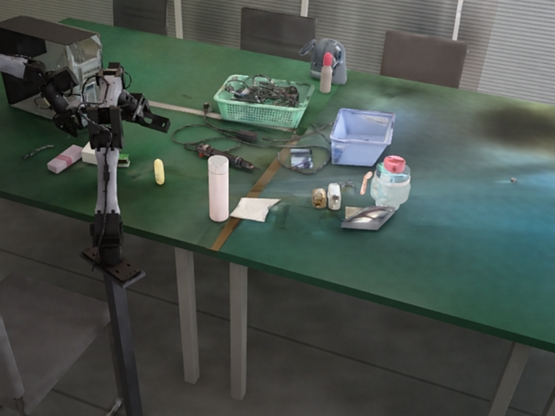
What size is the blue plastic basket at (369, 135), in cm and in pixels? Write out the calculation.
True span: about 22.8 cm
Edges: (330, 135), (390, 140)
Span in pixels = sqrt((390 - 330)^2 + (140 - 135)^2) = 60 px
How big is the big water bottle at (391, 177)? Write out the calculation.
True span: about 17.0 cm
Edges: (385, 206), (397, 156)
Span in pixels = sqrt((397 - 385)^2 + (206 - 156)^2) = 51 px
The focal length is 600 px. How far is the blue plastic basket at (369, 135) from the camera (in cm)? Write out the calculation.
Depth = focal length * true span / span in pixels = 600 * 22.8 / 60 = 228.0 cm
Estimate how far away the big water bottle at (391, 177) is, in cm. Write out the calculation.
Depth = focal length * true span / span in pixels = 600 * 17.0 / 51 = 200.0 cm
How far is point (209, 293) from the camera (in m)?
2.77
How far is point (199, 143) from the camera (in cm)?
238.1
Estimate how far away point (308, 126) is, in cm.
254.4
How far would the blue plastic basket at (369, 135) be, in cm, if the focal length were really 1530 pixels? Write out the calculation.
Depth = focal length * true span / span in pixels = 1530 * 22.8 / 60 = 581.4 cm
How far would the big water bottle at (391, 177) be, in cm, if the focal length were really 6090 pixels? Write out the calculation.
Depth = focal length * true span / span in pixels = 6090 * 17.0 / 51 = 2030.0 cm
